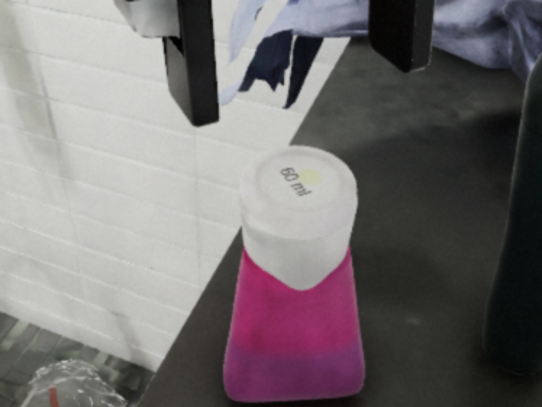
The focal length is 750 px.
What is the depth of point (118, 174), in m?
1.086
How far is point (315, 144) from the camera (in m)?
0.421
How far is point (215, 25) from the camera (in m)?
0.855
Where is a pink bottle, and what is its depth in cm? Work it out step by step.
Location: (316, 330)
Endpoints: (237, 275), (353, 270)
Size in the image = √((353 − 237)² + (275 − 270)²) = 116 px
True size ≈ 4.0 cm
Depth = focal length × true size / size in the image = 750 × 4.0 / 116 = 25.9 cm
